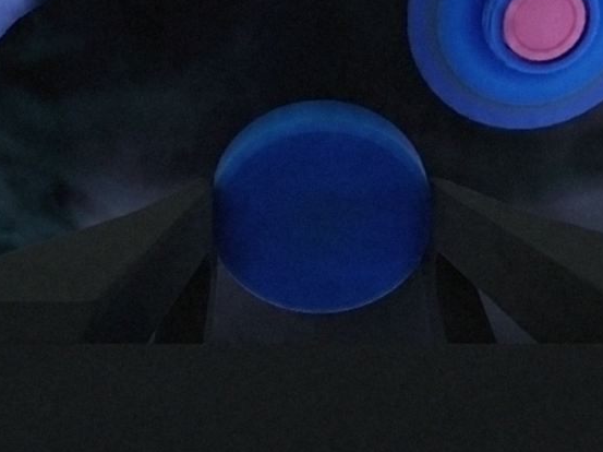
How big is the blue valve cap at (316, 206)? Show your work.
True size ≈ 3.5 cm
Opposite edges: (212, 206), (430, 206)
Apparent size = 430 - 212 = 218 px
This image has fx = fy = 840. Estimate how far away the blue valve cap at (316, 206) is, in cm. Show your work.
Distance = focal length · true size / apparent size = 840 · 3.5 / 218 = 13.5 cm
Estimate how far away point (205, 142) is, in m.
0.174
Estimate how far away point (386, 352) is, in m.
0.062
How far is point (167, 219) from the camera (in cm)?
10.1
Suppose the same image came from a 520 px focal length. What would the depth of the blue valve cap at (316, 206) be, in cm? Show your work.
Distance = focal length · true size / apparent size = 520 · 3.5 / 218 = 8.3 cm
